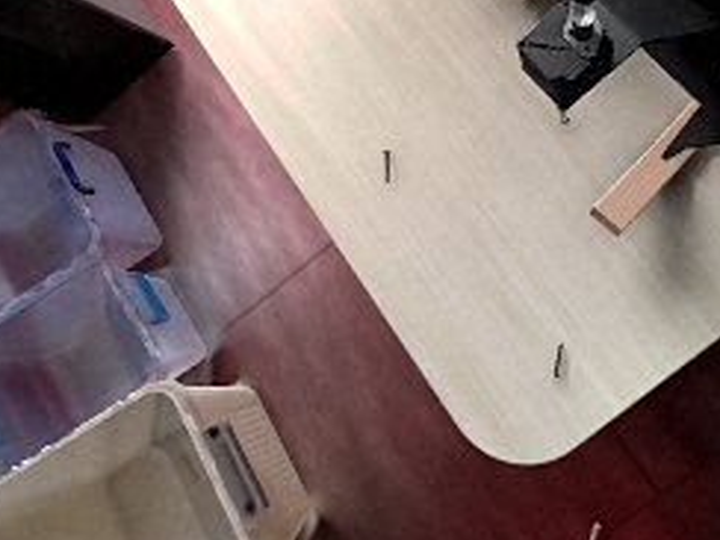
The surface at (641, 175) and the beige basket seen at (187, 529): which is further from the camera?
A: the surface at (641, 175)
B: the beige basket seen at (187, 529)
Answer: B: the beige basket seen at (187, 529)
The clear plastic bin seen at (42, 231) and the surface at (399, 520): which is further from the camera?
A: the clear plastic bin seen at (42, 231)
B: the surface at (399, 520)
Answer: A: the clear plastic bin seen at (42, 231)
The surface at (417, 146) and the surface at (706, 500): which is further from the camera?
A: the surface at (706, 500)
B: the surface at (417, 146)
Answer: A: the surface at (706, 500)
